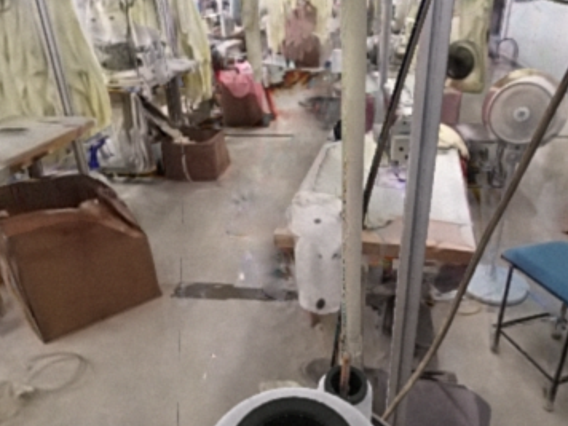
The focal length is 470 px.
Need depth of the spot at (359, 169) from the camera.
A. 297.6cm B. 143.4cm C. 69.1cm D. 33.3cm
D. 33.3cm
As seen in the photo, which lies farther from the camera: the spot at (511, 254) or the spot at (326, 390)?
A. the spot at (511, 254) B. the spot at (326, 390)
A. the spot at (511, 254)
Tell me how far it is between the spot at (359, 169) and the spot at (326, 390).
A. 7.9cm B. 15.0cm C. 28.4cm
B. 15.0cm
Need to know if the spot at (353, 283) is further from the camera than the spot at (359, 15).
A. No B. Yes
B. Yes
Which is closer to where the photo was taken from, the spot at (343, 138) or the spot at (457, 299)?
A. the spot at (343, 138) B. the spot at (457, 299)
A. the spot at (343, 138)
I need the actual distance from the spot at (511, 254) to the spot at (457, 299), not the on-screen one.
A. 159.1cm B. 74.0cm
A. 159.1cm
